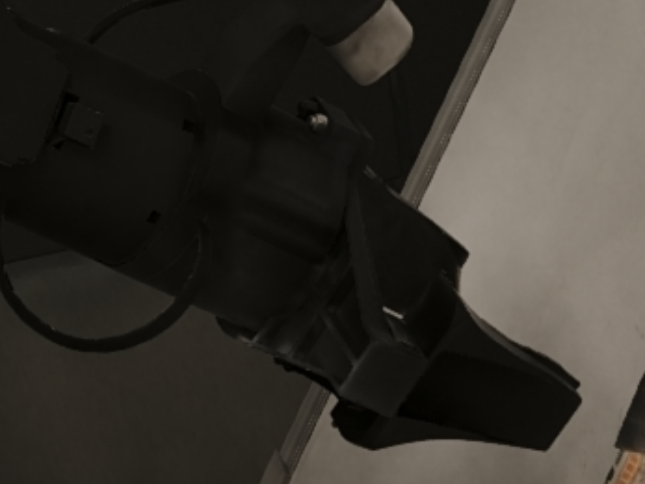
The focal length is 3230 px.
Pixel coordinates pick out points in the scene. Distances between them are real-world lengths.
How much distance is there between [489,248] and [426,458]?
0.280ft

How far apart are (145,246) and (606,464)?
249 mm

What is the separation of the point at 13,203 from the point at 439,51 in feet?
6.437

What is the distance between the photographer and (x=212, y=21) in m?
2.799

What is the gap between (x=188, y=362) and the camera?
275.1 centimetres

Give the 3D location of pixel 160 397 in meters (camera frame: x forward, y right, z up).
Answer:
(2.709, -0.136, -0.130)

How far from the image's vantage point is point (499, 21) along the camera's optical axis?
1.297 m

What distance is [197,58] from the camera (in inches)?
110.76

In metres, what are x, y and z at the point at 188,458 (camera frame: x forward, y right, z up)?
(2.624, -0.109, -0.176)

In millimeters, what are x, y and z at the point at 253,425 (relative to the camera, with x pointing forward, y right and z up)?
(2655, -57, -151)

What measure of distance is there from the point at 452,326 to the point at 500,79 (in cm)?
37.3

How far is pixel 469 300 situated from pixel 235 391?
1456mm

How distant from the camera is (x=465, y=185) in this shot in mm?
1288

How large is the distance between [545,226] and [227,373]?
5.024 ft

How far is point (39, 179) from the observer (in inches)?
35.76

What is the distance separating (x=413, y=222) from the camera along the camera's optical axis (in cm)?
104.0

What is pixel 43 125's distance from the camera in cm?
90.1

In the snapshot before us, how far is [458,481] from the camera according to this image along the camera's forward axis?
122.3 cm
